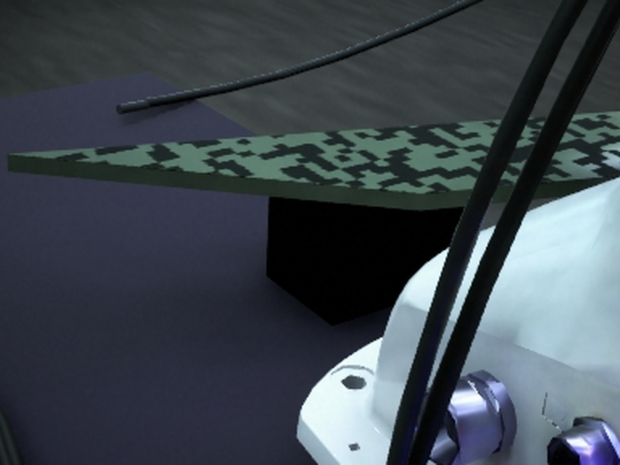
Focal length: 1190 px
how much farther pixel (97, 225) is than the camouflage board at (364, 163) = 8.4cm.
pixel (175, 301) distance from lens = 51.1cm.
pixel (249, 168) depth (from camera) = 47.6cm.
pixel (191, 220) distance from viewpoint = 58.1cm.
